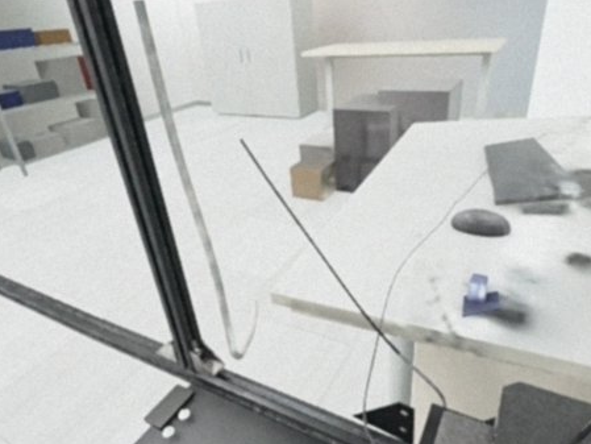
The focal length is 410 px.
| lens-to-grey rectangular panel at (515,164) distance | 93.9cm |
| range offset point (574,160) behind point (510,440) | 70.7cm |
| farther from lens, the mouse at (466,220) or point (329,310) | the mouse at (466,220) |
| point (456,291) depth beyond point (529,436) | 31.1cm |
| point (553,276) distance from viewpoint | 58.4cm |
